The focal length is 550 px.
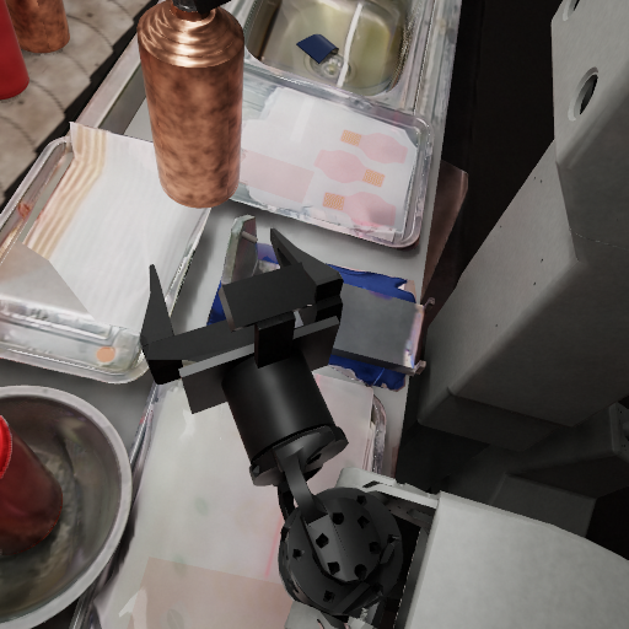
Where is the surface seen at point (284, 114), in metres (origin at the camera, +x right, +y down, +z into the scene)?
(-0.046, -0.307, 0.843)

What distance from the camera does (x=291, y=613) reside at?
0.287 m

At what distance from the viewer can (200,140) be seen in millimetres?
456

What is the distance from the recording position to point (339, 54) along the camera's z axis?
105.0 cm

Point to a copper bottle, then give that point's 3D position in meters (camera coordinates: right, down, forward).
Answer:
(211,81), at (-0.077, -0.174, 0.409)

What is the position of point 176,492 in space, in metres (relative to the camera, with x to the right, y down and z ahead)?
(-0.133, 0.171, 0.527)

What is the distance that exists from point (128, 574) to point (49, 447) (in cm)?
14.7

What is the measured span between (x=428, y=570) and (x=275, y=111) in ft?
2.401

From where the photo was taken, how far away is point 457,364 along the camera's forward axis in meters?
0.639

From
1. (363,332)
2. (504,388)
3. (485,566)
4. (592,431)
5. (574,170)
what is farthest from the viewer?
(592,431)

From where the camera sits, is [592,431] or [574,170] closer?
[574,170]

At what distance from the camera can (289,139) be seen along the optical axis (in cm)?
81.7

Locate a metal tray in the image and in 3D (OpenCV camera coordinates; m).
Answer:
(252, 109), at (-0.095, -0.313, 0.839)

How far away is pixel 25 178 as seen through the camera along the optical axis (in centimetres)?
63.0

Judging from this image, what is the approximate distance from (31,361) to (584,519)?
89.5cm

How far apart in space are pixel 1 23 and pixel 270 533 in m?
0.652

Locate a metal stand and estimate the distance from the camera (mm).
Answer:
(377, 331), 661 mm

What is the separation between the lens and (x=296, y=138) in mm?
821

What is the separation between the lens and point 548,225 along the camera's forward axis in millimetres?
490

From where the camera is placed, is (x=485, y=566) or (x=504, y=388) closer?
(x=485, y=566)
